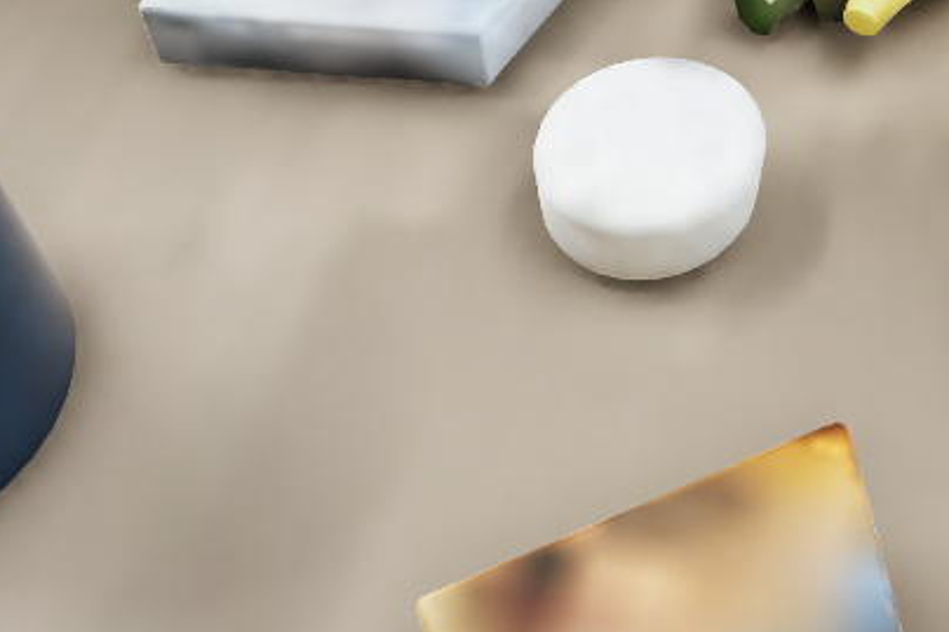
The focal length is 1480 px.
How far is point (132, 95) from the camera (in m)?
0.34
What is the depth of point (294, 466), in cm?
27.8
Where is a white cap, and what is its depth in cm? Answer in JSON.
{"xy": [611, 165], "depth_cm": 27.9}
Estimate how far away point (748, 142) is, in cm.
27.9
